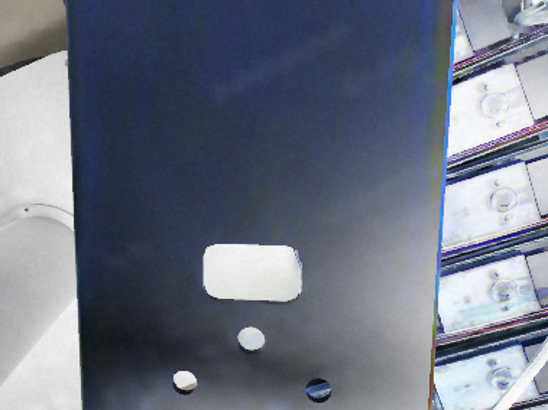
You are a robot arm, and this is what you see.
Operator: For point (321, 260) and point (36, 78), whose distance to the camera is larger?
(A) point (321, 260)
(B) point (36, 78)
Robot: B
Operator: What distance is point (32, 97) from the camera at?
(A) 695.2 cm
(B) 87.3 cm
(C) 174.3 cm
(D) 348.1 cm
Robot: B
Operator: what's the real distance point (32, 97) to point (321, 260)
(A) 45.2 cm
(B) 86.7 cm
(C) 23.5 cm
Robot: B
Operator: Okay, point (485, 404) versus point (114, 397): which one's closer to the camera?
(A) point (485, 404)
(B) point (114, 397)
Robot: B
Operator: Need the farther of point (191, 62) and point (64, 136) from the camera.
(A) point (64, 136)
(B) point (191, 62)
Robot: A
